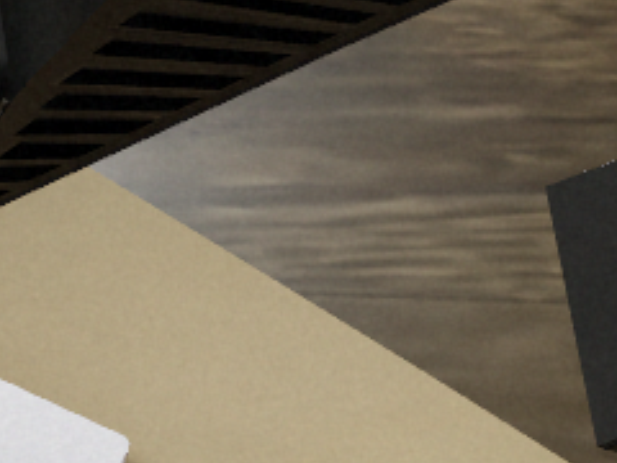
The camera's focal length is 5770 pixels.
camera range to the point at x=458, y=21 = 89 centimeters
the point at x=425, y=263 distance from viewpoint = 82 centimeters
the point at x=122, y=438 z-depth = 74 centimeters
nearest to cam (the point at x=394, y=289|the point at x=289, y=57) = The point at x=289, y=57
